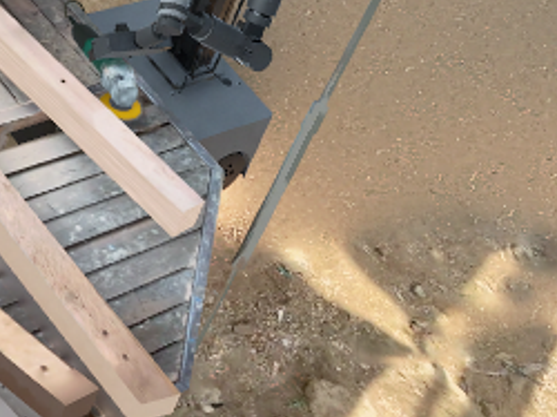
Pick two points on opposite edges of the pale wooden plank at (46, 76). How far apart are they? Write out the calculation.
True size ≈ 10.1 cm
Endpoints: (28, 95), (60, 63)
Size in the image = √((60 - 28)² + (95 - 63)²) = 45 px
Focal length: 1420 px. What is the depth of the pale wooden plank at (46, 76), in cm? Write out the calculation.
Distance from the camera = focal length · true size / size in the image = 1420 · 10.1 / 45 = 318.7 cm
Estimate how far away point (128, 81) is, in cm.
322.9
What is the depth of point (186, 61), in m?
4.009
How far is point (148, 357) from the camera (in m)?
2.711
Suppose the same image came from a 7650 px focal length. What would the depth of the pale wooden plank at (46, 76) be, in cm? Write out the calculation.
Distance from the camera = focal length · true size / size in the image = 7650 · 10.1 / 45 = 1717.0 cm
